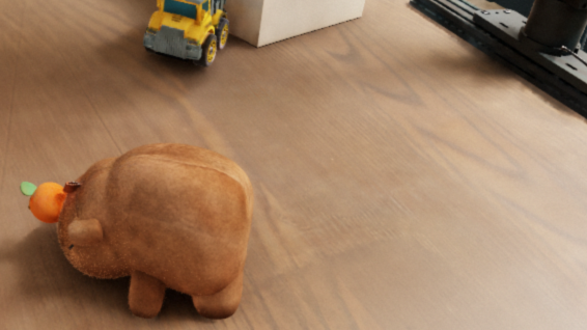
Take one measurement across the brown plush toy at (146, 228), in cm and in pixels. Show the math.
Actual span ≈ 10.9 cm
Endpoints: (56, 226), (249, 232)
Span in pixels = √((249 - 56)² + (232 - 226)²) = 193 px
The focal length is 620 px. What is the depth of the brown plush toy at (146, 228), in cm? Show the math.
Distance from the camera = focal length · actual span / span in pixels = 620 · 10.9 / 193 = 35.0 cm
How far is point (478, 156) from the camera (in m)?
0.560
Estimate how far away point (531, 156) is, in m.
0.577
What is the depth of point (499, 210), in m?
0.498
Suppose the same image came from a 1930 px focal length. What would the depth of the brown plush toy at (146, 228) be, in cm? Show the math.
Distance from the camera = focal length · actual span / span in pixels = 1930 · 10.9 / 193 = 109.0 cm
